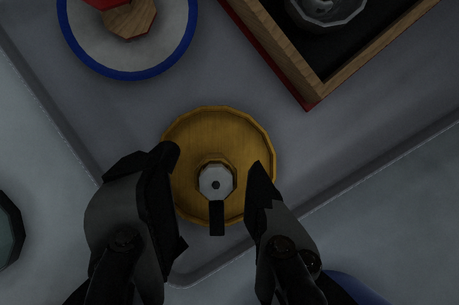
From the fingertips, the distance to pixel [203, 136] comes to 8.1 centimeters.
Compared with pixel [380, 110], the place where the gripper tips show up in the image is lower.
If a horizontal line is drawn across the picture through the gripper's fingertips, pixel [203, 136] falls above it.
